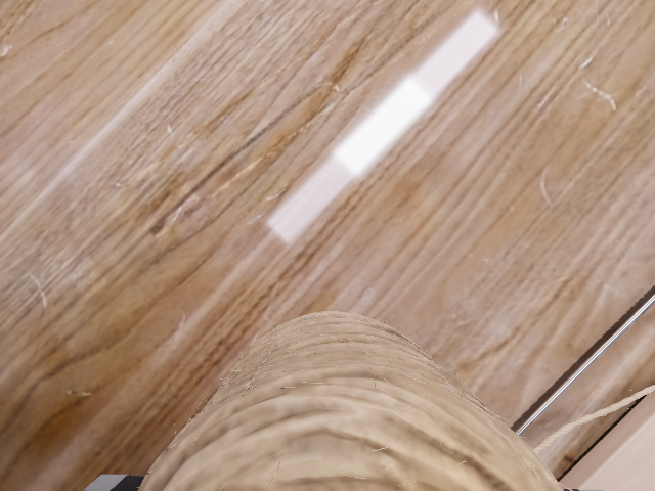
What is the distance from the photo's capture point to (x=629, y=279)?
0.665 ft

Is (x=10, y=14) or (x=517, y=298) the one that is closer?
(x=517, y=298)

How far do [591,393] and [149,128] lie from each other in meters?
0.267

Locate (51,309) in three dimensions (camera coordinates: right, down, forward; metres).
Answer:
(-0.147, 0.034, 0.213)

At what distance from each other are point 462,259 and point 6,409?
9.87 inches

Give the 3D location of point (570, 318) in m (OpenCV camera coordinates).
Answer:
(0.123, 0.037, 0.202)

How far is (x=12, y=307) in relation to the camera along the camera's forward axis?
214 mm

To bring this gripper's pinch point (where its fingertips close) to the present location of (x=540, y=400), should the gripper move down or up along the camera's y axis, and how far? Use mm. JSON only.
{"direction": "down", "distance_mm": 24}

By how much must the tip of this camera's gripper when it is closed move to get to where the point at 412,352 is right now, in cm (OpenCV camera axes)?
(1.4, -3.1, 0.4)

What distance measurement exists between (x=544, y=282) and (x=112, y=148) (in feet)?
0.787

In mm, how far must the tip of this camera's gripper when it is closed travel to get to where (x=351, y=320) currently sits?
43

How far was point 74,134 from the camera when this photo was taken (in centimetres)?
21.9

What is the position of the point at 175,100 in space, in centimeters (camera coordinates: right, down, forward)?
(-8.3, -7.9, 21.9)

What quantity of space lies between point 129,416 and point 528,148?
250mm

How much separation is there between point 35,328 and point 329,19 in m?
0.229

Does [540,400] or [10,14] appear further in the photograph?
[10,14]

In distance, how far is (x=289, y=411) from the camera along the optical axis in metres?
0.048

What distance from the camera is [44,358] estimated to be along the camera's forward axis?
0.692 feet

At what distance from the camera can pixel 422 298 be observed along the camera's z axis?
206mm

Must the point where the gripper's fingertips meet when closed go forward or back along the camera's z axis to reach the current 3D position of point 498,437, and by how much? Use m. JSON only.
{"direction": "back", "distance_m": 0.028}

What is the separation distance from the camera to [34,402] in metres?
0.210

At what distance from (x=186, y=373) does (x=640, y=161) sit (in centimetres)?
25.9

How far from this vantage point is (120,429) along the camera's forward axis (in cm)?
20.7

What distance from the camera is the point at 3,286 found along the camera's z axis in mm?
215
